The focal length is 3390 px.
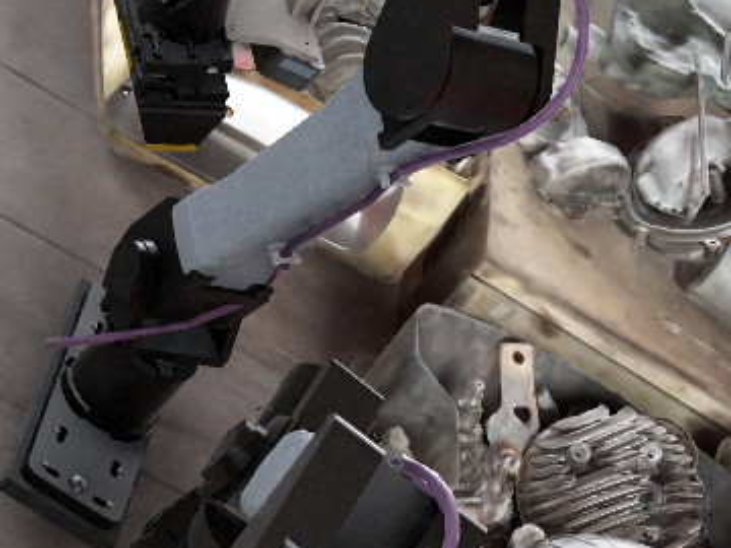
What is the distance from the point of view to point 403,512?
1.59 meters

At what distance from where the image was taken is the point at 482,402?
7.746 feet

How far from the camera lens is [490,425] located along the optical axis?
2.30m

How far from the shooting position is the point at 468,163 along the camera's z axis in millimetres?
2504

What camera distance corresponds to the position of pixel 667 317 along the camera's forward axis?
2468 millimetres

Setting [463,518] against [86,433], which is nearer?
[463,518]

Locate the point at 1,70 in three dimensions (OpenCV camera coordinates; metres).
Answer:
(-0.258, -0.144, 2.394)

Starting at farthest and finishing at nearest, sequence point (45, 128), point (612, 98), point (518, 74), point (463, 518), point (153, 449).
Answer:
1. point (612, 98)
2. point (45, 128)
3. point (153, 449)
4. point (518, 74)
5. point (463, 518)

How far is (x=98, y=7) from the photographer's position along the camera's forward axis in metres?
2.52

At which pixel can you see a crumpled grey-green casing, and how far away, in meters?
[719, 41], 2.531 meters

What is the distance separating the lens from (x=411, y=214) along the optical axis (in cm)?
246.7

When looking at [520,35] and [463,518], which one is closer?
[463,518]

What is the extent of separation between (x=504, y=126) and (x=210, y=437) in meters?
0.43

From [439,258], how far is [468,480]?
238 mm

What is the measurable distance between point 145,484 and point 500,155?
435 mm

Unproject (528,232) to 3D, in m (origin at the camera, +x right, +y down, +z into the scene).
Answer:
(0.118, -0.030, 2.437)

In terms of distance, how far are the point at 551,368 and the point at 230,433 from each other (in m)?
0.59

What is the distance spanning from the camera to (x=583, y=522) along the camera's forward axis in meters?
2.27
